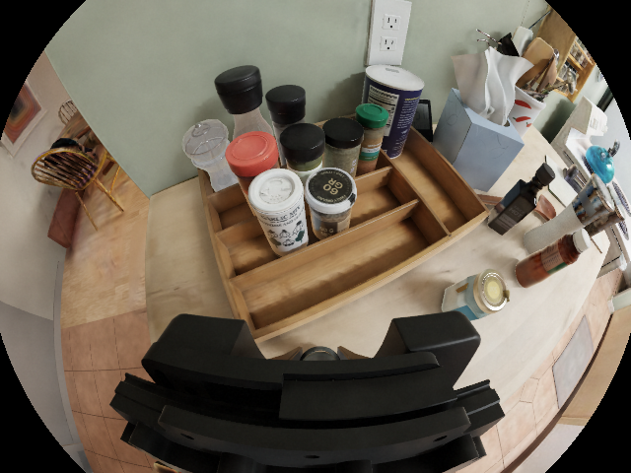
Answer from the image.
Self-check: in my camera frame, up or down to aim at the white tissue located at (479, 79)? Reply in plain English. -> Looks like up.
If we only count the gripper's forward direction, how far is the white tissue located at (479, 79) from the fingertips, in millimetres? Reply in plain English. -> 169 millimetres.
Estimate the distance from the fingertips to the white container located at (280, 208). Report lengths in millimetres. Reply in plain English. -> The gap is 117 millimetres.
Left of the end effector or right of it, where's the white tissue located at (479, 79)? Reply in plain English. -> Looks like right.
